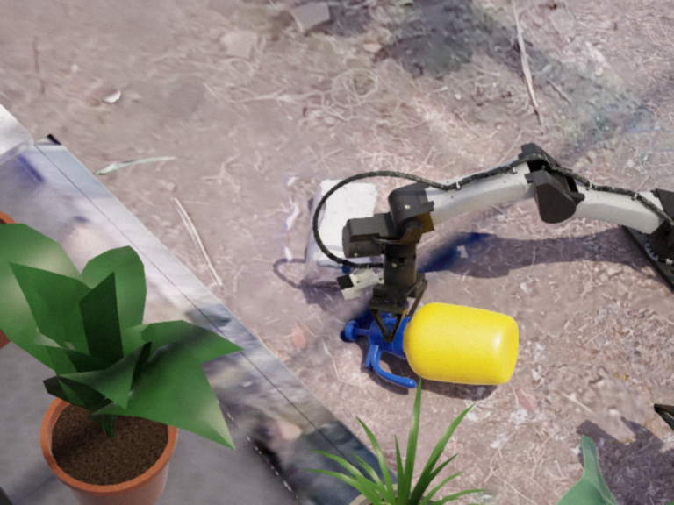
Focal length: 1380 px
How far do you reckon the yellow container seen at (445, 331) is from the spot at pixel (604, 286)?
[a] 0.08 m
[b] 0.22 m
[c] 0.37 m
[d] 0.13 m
[c] 0.37 m

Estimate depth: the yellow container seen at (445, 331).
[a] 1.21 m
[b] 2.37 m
[b] 2.37 m

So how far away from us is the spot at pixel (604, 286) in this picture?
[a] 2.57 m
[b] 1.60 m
[a] 2.57 m

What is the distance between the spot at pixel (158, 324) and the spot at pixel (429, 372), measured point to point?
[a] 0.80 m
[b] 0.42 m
[a] 0.80 m

